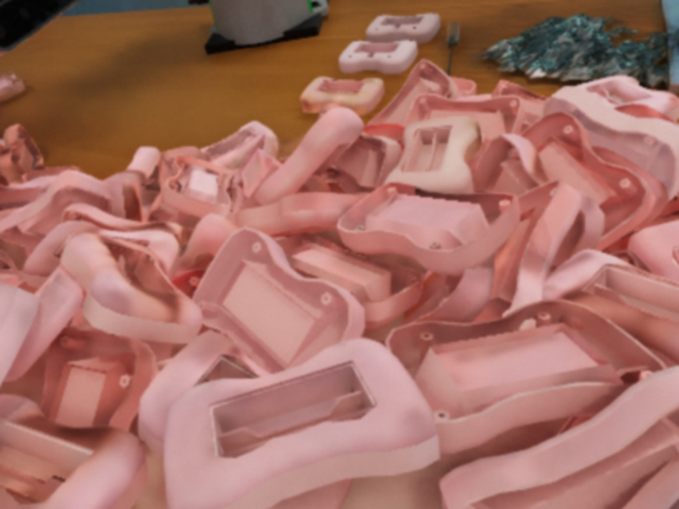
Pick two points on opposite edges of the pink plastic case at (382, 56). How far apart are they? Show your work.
Physical span ≈ 8.6 cm
Endpoints: (340, 56), (416, 56)
Apparent span = 416 − 340 = 76 px
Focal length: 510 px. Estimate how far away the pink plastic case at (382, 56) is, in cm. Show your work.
Distance from the camera = focal length × physical span / apparent span = 510 × 8.6 / 76 = 57.7 cm
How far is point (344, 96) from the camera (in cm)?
53.0
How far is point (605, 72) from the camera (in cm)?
45.7
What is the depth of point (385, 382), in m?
0.167
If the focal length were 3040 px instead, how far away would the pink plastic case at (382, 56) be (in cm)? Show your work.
Distance from the camera = focal length × physical span / apparent span = 3040 × 8.6 / 76 = 344.0 cm
